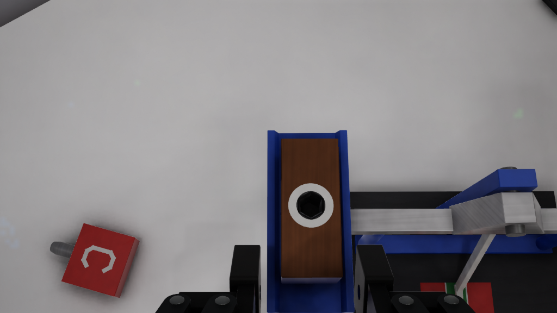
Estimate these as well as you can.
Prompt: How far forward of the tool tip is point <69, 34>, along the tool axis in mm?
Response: 153 mm

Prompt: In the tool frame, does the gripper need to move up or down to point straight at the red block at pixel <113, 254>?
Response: down

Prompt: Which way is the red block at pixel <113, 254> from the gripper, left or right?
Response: left

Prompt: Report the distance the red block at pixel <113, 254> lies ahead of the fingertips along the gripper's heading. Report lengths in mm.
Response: 78 mm

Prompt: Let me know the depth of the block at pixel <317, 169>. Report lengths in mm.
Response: 182 mm

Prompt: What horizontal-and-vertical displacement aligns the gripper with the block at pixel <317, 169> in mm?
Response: right 4 mm / up 20 mm

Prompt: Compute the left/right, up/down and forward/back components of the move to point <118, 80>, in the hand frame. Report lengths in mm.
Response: left 87 mm / up 26 mm / forward 138 mm

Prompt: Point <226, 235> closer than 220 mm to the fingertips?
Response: yes

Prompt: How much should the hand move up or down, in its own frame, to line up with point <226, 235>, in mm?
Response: down 35 mm

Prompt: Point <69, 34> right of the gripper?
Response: no

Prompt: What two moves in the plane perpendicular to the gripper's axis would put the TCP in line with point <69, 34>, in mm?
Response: left 114 mm / up 46 mm

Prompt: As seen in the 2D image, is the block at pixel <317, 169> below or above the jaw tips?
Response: above

